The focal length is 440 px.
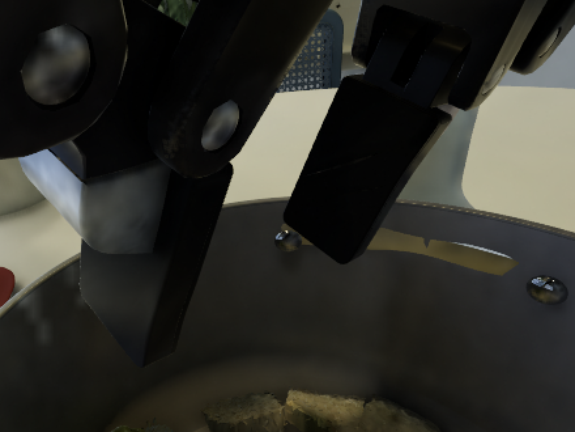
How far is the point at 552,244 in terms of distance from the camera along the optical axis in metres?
0.17

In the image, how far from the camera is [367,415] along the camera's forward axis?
202 mm

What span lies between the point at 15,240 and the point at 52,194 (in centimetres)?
40.8

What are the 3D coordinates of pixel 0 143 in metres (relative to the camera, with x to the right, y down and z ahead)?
(-0.019, -0.005, 0.026)

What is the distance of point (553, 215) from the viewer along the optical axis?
445mm

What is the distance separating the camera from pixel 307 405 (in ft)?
0.66

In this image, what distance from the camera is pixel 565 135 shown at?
61.4 centimetres

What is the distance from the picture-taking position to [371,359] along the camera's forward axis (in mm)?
215

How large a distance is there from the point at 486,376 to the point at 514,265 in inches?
1.86

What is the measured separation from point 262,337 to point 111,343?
75 millimetres

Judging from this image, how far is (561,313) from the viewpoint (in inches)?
6.74

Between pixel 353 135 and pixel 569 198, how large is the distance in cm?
41.9

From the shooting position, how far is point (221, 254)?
0.18 m

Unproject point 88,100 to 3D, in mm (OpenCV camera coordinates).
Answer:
(-14, -8, 30)

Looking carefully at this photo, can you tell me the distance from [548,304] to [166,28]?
0.17 m

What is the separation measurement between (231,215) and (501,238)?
89 millimetres

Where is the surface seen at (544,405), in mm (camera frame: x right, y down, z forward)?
(83, 68, 180)

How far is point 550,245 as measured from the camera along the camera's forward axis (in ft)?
0.55
